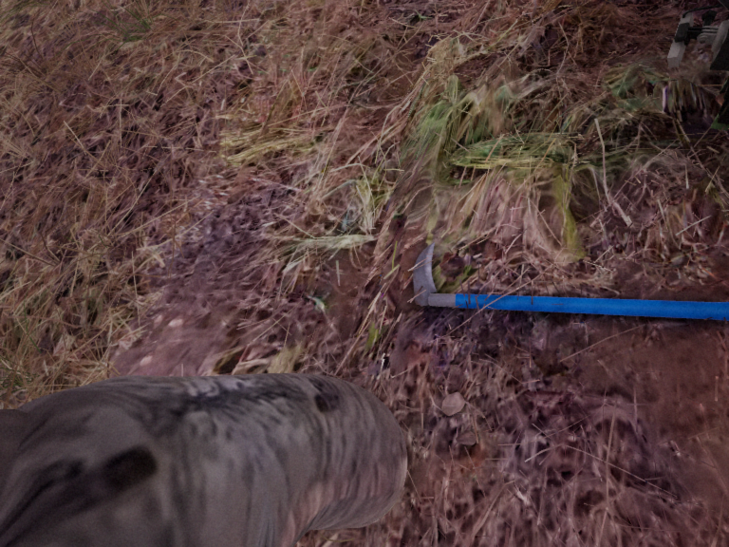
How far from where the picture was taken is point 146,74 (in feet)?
4.829

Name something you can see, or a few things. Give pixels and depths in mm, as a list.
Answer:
- blue pole [700, 309]: 670 mm

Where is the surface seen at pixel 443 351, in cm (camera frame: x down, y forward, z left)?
(14.6, 80.2, -14.7)

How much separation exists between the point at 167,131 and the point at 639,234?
1263mm

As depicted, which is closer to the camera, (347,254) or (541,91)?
(541,91)

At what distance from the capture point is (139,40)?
1569 mm

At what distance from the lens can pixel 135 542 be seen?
316 mm

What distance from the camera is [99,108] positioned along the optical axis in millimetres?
1472

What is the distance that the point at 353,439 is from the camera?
20.41 inches

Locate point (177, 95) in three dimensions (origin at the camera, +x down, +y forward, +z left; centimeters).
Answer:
(-56.2, 136.4, 59.2)

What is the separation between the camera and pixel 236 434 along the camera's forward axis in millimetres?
407

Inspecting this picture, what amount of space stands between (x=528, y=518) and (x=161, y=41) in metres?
1.740

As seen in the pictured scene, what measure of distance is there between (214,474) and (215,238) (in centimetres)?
86.0

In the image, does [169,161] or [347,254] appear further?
[169,161]

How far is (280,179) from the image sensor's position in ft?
3.765

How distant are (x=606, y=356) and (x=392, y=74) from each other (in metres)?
0.861

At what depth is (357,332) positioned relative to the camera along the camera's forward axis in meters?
0.889

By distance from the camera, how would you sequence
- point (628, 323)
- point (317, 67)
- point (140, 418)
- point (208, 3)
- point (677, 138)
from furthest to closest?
point (208, 3) > point (317, 67) > point (677, 138) > point (628, 323) > point (140, 418)
